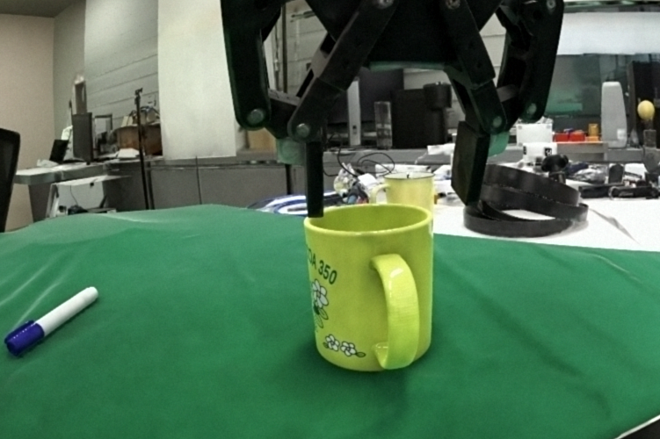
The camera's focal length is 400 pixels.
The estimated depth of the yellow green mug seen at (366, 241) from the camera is 9 in.
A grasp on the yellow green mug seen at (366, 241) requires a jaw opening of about 3 in.
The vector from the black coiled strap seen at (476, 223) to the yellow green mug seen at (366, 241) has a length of 18 in.
